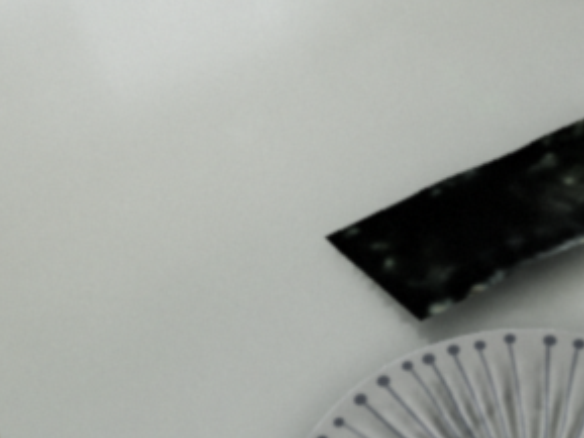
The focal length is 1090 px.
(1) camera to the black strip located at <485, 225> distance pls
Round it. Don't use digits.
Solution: twenty-seven centimetres
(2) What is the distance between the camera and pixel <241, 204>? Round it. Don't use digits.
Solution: twenty-nine centimetres
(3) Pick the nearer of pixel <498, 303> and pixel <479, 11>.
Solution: pixel <498, 303>
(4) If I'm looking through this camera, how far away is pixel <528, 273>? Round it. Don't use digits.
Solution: twenty-six centimetres
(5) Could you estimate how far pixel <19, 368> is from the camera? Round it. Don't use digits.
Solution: twenty-seven centimetres
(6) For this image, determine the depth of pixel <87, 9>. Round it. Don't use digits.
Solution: thirty-seven centimetres
